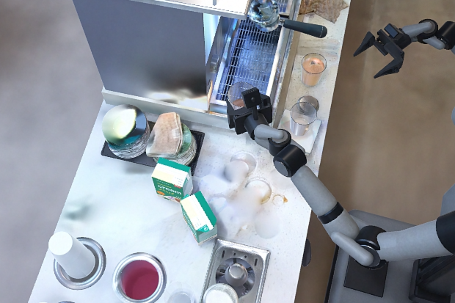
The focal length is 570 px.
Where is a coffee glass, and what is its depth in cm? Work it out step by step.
Position in the image: (309, 63)
Endpoints: (313, 53), (313, 86)
Apparent size = 86 - 53 = 33 px
Real size ~ 10.8 cm
Distance from the camera = focal length * real size / apparent size = 570 * 10.8 / 33 = 186.5 cm
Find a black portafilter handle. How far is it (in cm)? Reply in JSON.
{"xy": [315, 30], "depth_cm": 159.1}
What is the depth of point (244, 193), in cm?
170.7
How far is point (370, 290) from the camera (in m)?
2.19
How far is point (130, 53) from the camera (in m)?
1.52
